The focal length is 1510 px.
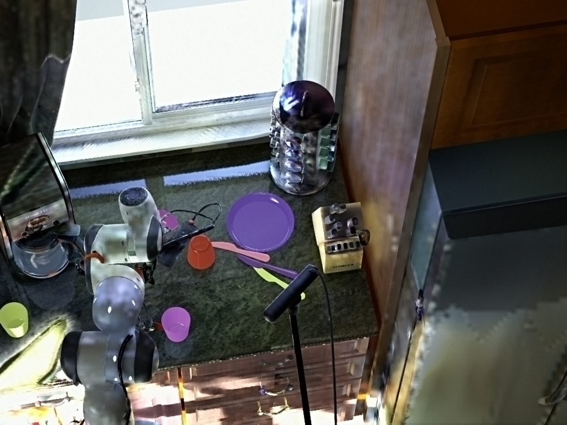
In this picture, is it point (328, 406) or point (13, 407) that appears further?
point (328, 406)

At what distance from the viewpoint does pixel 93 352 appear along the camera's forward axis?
3.31 metres

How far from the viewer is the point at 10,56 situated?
143.72 inches

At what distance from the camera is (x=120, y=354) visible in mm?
3309

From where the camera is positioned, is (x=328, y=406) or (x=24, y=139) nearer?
(x=24, y=139)

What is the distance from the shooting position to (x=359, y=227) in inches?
156.54

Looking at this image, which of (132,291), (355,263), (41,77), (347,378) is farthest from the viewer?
(347,378)

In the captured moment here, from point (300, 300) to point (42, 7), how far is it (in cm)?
91.5

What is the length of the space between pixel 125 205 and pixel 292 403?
112.0 centimetres

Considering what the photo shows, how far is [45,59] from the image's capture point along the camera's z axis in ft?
12.31

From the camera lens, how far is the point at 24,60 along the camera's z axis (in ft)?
12.24

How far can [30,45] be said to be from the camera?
365.5cm

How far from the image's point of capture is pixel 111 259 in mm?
3646

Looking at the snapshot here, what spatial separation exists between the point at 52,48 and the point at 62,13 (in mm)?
188

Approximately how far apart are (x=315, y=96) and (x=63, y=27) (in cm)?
73.1

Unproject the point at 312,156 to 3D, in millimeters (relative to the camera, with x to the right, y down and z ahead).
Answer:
(77, -152, 4087)

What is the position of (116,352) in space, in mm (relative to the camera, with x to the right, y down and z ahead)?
(-367, 307, 3316)
